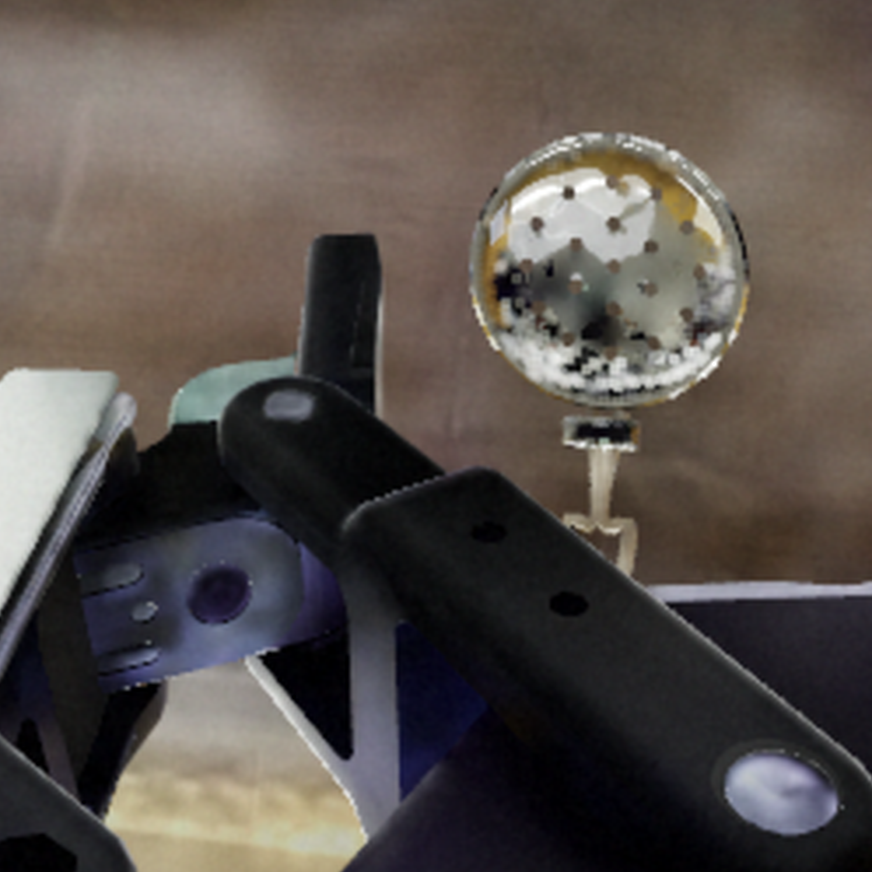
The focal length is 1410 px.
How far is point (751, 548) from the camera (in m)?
0.274
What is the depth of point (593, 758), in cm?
7.8
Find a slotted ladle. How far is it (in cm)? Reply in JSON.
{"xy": [541, 337], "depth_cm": 23.2}
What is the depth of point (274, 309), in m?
0.295
